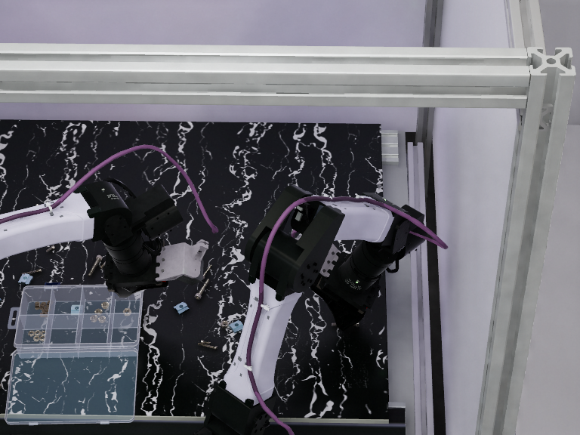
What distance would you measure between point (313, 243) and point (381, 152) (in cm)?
76.1

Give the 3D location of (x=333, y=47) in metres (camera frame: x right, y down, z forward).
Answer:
(0.039, -0.153, 1.250)

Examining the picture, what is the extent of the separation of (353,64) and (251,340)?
79.1cm

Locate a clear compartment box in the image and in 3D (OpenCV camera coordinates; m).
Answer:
(66,369), at (-0.361, 0.246, 2.235)

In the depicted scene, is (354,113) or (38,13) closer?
(38,13)

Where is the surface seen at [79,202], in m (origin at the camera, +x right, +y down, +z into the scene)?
(-0.313, -0.023, 2.059)

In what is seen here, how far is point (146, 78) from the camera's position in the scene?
1.238m

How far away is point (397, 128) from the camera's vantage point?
107.17 inches

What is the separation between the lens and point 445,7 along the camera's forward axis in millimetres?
2440

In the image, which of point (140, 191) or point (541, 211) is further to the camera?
point (140, 191)

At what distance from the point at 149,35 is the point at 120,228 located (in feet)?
1.966

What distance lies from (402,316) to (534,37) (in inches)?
43.12

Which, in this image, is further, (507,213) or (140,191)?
(140,191)

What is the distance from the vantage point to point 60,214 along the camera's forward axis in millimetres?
2034

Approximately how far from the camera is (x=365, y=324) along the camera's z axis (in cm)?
231.8

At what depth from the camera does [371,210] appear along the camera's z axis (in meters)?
2.026

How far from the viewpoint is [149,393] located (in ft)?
7.293

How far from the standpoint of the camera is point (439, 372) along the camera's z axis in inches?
126.09
